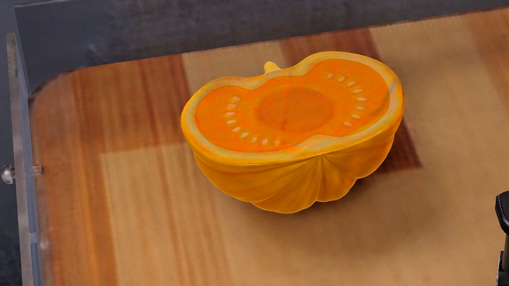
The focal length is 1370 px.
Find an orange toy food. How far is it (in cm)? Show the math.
Pixel: (320, 137)
Endpoints: (197, 162), (404, 99)
Size in the image = sqrt((404 - 197)**2 + (162 - 99)**2) = 216 px
Real size ~ 5.8 cm
Distance from the camera = focal length * real size / size in the image = 1370 * 5.8 / 216 = 36.8 cm
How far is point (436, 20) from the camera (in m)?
0.445
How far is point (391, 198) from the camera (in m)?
0.388
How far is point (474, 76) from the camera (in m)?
0.425
